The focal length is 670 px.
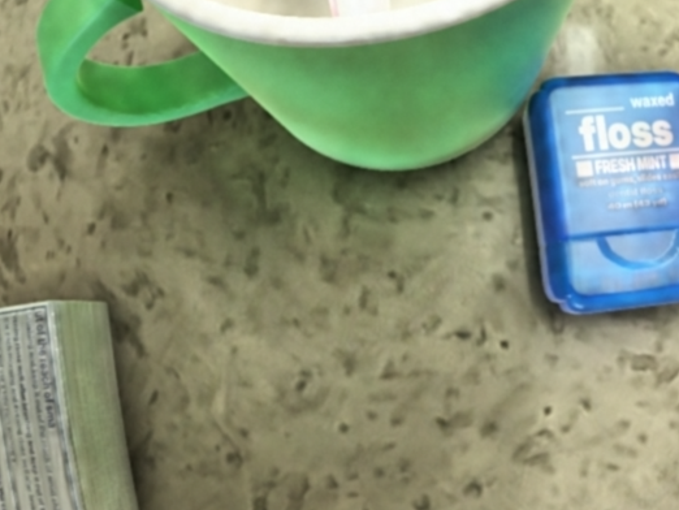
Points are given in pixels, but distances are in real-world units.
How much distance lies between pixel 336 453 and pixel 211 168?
74 millimetres

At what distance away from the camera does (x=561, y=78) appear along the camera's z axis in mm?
136

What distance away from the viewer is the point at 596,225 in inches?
5.17

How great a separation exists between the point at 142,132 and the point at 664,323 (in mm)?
137

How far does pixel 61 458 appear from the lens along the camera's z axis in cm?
13.1

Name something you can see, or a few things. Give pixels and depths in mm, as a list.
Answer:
- blue floss (649, 201): 130 mm

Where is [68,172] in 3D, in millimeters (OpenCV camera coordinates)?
(-73, -22, 170)

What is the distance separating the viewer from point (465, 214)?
0.501ft

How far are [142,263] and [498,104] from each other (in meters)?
0.095

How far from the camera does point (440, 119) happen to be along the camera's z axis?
10.9 cm

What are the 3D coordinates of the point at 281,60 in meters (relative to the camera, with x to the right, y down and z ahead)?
(-0.007, -0.023, 0.079)

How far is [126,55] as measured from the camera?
17.1 centimetres

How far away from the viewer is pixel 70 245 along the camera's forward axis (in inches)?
6.62

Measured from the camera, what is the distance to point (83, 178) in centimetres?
16.9

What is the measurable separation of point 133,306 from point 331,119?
0.084 metres
